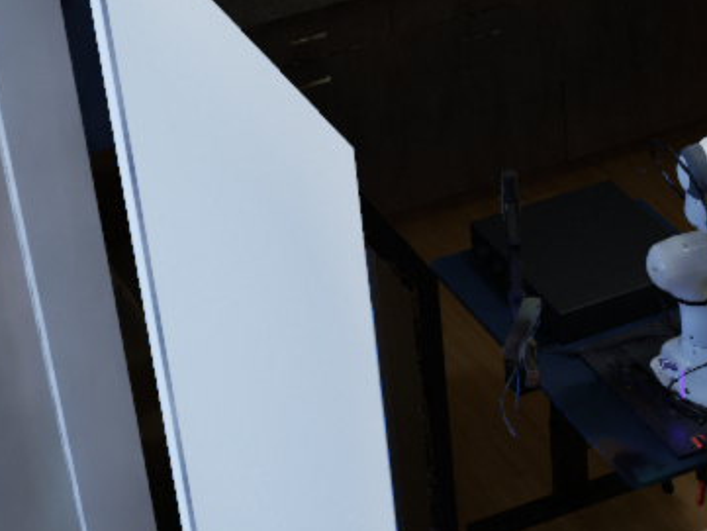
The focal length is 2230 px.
Input: the depth at point column 122, row 371? In cm, please. No need to be exact.
Output: Roughly 473 cm
Input: As seen in the photo, which lies farther from the camera: point column 655, row 363 or point column 218, row 349?
Output: Point column 655, row 363
Input: What depth would a depth sensor at the camera report for point column 194, row 410? In cm, please. No need to be exact.
Output: Roughly 354 cm
Input: Point column 435, row 328 vs point column 486, row 435: is the first one nearer the camera?
Output: Yep
Input: Find the distance between point column 335, row 279 and the camera. In cm, please. No need to be exact.
Output: Roughly 260 cm
